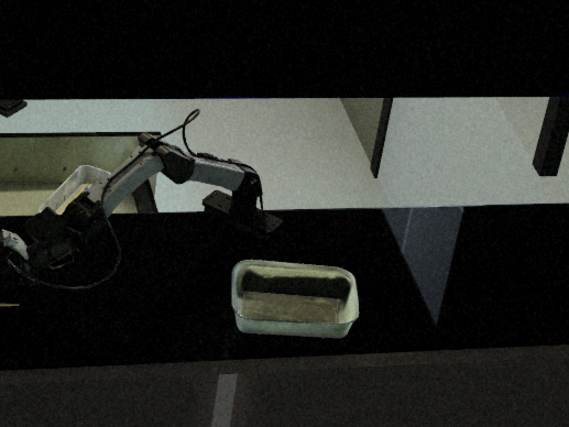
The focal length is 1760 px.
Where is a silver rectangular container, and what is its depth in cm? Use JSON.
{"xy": [325, 291], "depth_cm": 409.5}
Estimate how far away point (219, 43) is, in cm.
338.0
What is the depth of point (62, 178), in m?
4.669
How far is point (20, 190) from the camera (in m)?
4.618
